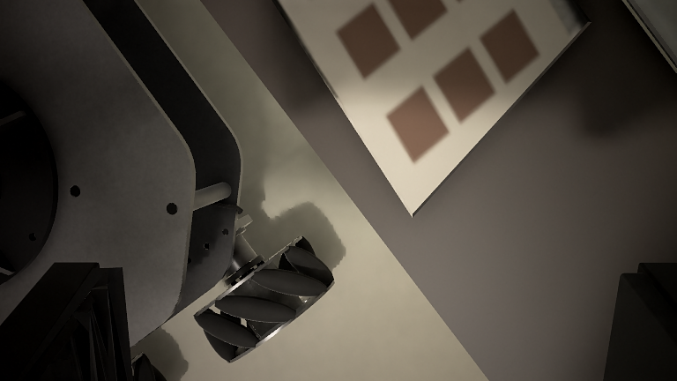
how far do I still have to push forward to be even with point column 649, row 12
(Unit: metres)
0.085 metres.
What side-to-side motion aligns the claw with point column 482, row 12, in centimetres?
Right by 3.5 centimetres.
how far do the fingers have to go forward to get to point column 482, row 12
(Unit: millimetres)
110 millimetres.
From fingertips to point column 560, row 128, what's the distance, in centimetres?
11.7 centimetres.
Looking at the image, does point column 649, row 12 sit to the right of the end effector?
Yep.
